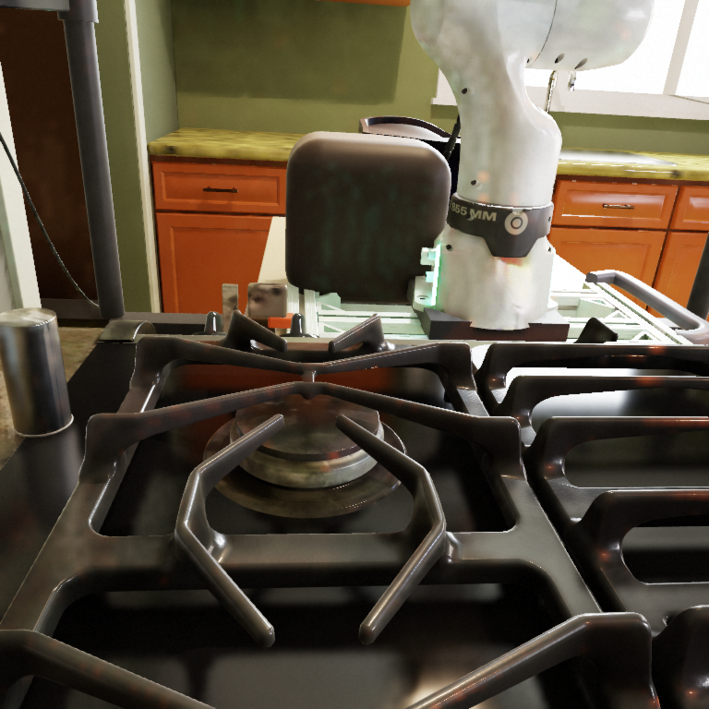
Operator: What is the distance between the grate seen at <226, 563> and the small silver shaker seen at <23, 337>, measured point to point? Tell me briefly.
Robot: Close to 193 mm.
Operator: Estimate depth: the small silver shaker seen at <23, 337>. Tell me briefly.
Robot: Close to 347 mm.
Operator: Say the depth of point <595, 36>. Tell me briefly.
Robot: 610 mm from the camera.
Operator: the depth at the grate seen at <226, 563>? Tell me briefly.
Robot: Approximately 249 mm.
